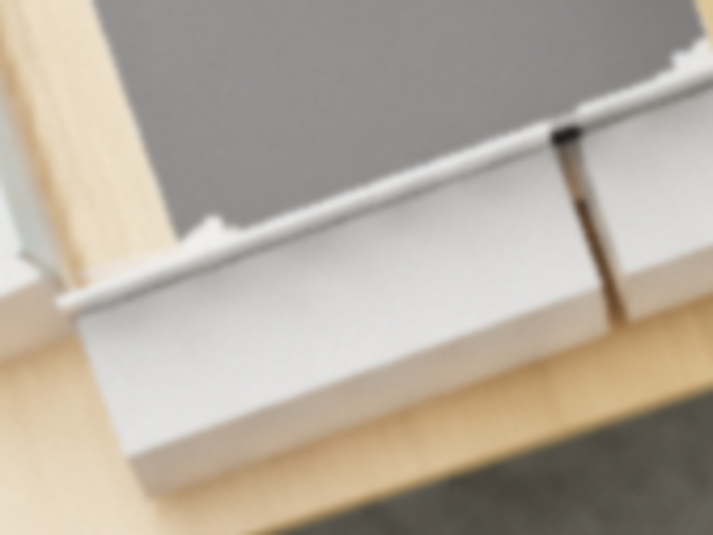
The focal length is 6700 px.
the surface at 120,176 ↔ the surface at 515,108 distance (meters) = 0.28
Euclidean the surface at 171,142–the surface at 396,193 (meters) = 0.30
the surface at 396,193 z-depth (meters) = 4.43
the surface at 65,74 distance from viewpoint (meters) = 4.70
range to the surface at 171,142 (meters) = 4.68
